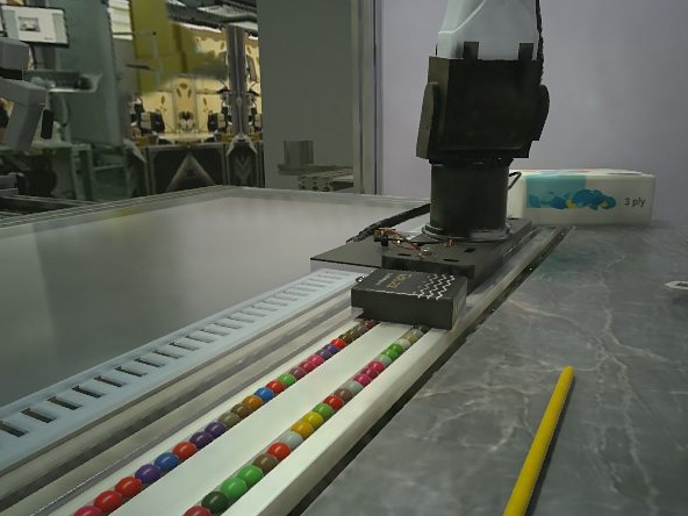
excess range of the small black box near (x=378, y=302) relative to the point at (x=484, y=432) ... 118 mm
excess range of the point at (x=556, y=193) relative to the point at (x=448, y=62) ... 195 mm
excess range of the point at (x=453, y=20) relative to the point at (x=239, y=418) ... 162 mm
